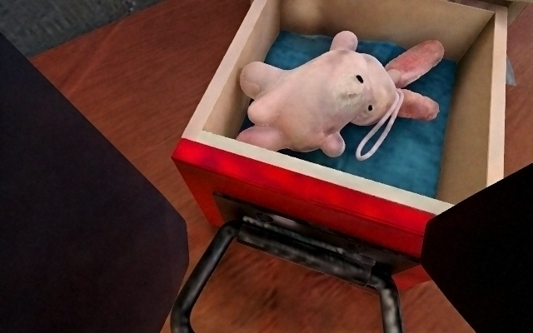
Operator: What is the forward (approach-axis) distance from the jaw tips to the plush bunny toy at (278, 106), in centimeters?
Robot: 6.7
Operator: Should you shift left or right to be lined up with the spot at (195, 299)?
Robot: left
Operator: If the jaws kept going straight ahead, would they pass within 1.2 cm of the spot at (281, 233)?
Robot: no
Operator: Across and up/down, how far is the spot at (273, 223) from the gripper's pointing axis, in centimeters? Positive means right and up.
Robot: (-0.6, -2.4)
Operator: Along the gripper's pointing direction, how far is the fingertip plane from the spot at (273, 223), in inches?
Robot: 2.2
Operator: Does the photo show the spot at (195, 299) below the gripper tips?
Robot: yes
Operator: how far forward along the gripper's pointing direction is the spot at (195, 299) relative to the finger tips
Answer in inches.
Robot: 1.7
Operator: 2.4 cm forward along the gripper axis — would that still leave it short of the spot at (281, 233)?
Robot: yes
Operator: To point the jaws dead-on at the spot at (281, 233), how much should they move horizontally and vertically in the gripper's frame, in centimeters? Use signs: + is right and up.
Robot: (-0.3, -2.9)
